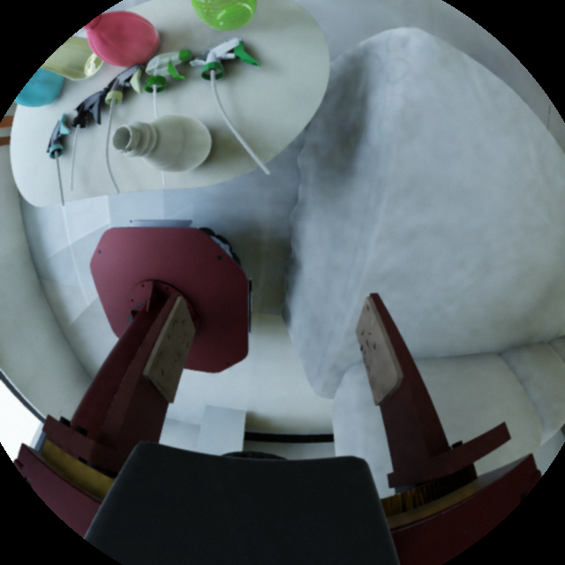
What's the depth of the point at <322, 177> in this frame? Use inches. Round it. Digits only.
18
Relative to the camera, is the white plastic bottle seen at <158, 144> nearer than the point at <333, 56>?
Yes
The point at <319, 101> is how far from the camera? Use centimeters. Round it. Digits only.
24
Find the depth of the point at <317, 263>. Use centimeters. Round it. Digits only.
52
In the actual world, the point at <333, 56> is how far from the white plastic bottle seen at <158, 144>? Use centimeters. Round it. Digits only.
70
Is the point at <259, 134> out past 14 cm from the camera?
Yes
